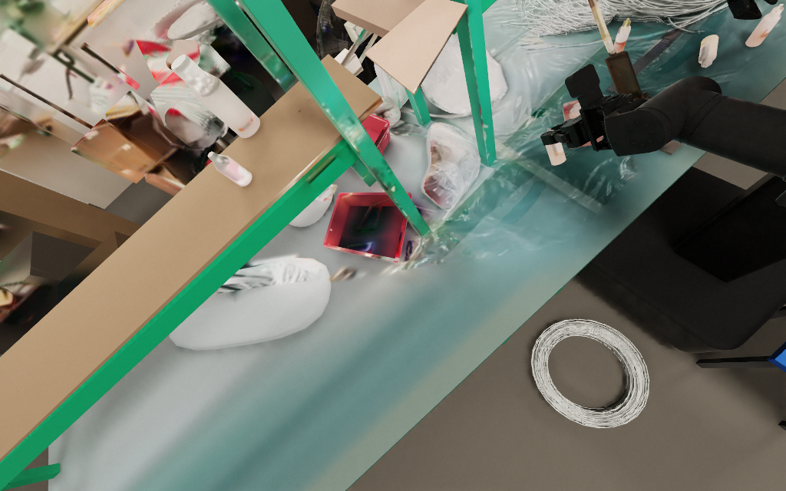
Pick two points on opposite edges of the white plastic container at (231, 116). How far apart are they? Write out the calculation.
True size ≈ 6.5 cm
Opposite edges: (205, 106), (225, 84)
Apparent size = √((225 − 205)² + (106 − 84)²) = 30 px
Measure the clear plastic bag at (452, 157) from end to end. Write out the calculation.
True size ≈ 30.3 cm
Opposite edges: (446, 210), (456, 127)
Apparent size = √((456 − 446)² + (210 − 127)²) = 84 px
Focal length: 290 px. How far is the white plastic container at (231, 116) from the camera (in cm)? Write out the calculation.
Distance from the camera = focal length × true size ÷ apparent size = 290 × 6.5 ÷ 30 = 62.8 cm
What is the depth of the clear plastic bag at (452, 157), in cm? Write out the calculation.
Distance from the camera = focal length × true size ÷ apparent size = 290 × 30.3 ÷ 84 = 104.6 cm
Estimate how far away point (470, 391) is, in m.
1.450
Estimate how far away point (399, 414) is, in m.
0.843
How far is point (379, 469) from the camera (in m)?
1.464
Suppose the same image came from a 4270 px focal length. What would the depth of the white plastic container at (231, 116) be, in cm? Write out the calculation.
Distance from the camera = focal length × true size ÷ apparent size = 4270 × 6.5 ÷ 30 = 925.2 cm
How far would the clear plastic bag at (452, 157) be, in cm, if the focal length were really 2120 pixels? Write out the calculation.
Distance from the camera = focal length × true size ÷ apparent size = 2120 × 30.3 ÷ 84 = 764.7 cm
